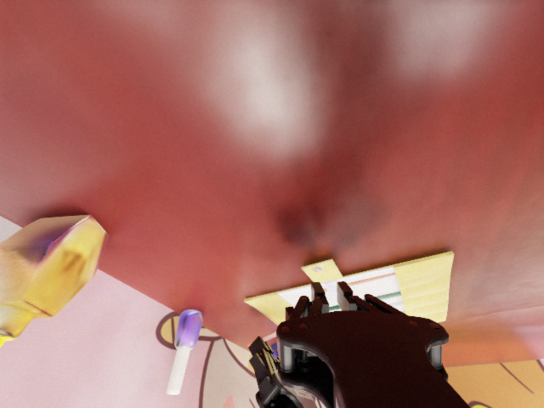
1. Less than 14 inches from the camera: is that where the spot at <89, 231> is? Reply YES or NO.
YES
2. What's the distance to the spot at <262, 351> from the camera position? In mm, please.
about 237 millimeters
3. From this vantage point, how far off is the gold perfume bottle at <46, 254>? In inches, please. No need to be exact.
about 5 inches
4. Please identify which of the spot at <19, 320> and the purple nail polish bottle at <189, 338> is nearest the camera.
the spot at <19, 320>
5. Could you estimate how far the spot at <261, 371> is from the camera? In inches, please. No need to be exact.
about 8 inches
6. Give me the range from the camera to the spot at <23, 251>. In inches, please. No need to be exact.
about 5 inches
